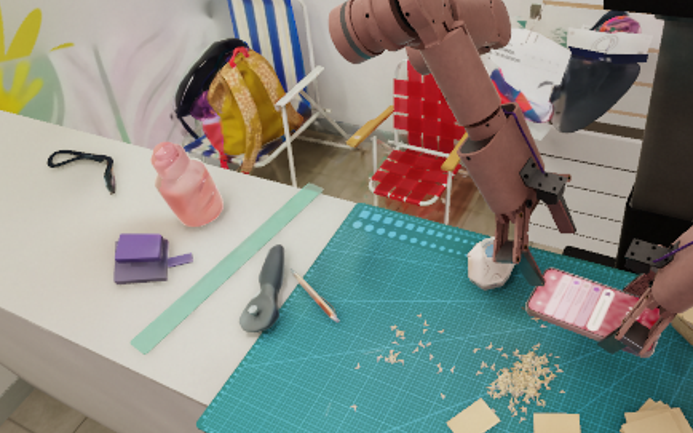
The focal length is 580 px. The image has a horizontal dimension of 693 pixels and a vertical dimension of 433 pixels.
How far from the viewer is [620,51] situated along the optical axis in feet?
4.773

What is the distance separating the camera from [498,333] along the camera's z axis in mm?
779

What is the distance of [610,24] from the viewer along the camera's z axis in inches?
58.17

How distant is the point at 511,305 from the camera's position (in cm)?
80.4

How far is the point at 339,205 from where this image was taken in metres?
1.046

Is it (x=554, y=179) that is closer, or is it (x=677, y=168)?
(x=554, y=179)

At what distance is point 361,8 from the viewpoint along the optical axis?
0.550 metres

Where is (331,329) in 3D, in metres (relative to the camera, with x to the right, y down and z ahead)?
(-0.021, 0.170, 0.856)

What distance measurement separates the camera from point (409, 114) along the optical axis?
2.403 meters

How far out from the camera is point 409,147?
2454 mm

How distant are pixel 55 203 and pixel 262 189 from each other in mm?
440

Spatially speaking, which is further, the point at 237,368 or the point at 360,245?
the point at 360,245

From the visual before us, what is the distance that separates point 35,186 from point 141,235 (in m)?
0.376

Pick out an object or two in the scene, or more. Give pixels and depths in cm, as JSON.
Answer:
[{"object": "grey rotary cutter", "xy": [265, 317], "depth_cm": 88.2}, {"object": "small tan card", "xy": [550, 424], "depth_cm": 66.8}, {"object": "red folding chair", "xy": [436, 130], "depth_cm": 236.1}]

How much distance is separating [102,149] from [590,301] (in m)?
1.094

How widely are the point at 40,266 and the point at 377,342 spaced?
672 mm

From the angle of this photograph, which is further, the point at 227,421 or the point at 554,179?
the point at 227,421

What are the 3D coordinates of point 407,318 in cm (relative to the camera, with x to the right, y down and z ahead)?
(9.1, 15.1, 83.5)
